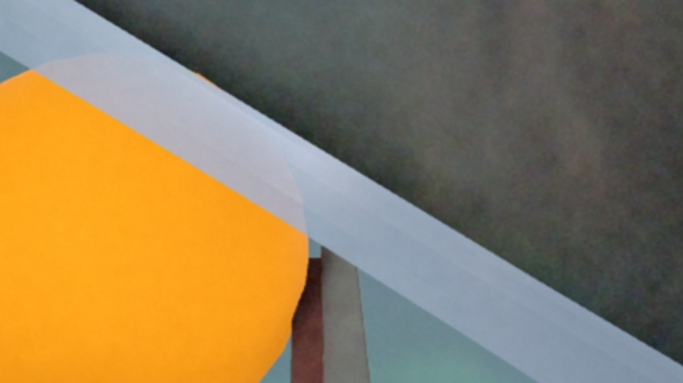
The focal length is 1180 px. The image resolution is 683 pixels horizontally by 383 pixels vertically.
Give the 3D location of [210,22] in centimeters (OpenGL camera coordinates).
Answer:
(-1.8, 2.3, -15.7)

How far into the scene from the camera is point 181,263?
10.1cm

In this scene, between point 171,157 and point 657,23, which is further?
point 657,23

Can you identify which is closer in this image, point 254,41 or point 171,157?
point 171,157

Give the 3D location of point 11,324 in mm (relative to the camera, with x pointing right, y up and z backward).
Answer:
(-28, -11, -100)

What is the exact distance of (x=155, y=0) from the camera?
15.4 cm

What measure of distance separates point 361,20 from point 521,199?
0.117 ft

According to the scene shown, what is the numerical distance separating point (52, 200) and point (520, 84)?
0.282ft

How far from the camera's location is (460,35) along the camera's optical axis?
0.164 meters

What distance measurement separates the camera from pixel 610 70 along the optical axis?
170 millimetres

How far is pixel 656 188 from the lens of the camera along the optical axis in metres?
0.177

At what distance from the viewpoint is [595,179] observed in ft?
0.571

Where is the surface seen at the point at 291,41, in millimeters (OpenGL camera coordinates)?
(-7, 20, -160)

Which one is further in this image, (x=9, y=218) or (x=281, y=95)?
(x=281, y=95)

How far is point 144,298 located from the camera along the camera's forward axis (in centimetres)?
10.0

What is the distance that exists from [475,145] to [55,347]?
8.4 cm

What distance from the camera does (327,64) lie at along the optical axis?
6.36 inches

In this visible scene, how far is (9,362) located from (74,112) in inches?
0.89

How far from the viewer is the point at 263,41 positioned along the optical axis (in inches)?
6.25
